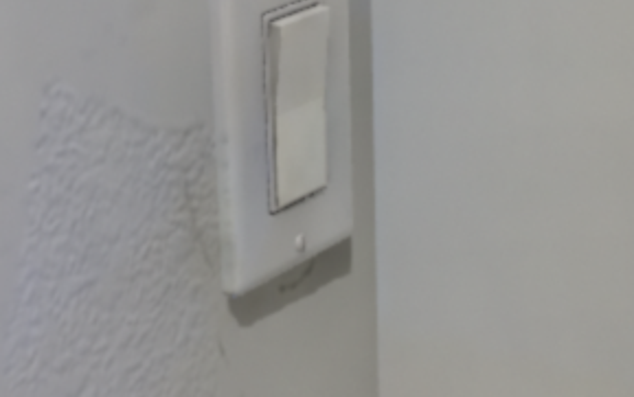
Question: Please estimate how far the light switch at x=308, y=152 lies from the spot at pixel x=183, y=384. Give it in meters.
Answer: ~0.086 metres

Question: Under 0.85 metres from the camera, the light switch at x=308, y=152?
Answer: yes

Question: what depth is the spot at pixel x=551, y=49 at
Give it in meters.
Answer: Roughly 0.622 metres from the viewpoint.

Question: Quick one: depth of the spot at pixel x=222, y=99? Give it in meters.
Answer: The camera is 0.584 metres from the spot at pixel x=222, y=99.

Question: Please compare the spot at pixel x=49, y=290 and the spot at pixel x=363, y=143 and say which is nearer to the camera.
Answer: The spot at pixel x=49, y=290 is closest.

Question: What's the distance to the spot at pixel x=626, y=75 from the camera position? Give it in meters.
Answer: Depth: 0.610 metres.

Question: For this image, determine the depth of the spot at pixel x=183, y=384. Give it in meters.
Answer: I'd say 0.599 metres.

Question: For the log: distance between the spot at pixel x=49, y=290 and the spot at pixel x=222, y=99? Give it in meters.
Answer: It comes to 0.088 metres.

